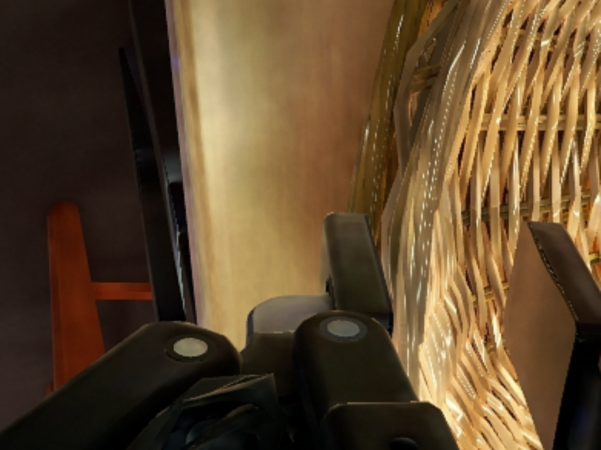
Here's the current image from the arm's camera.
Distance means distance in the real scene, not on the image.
how far pixel column 584, row 158 from pixel column 34, row 324
=> about 118.0 centimeters
Tell me: pixel column 449, row 286 or pixel column 2, row 355, which is nearer the camera?
=> pixel column 449, row 286
From the camera, how far is pixel column 377, row 148?
=> about 17.3 centimeters
Are the camera and pixel column 34, row 324 more than 70 centimeters apart?
=> yes
How far is pixel column 2, row 355 from pixel column 412, row 287?
=> about 125.1 centimeters
Compare pixel column 412, row 287 with pixel column 584, row 158: which one is closer to the camera?
=> pixel column 412, row 287
What's the distance to pixel column 314, row 397 from the camera position?
=> about 11.2 centimeters
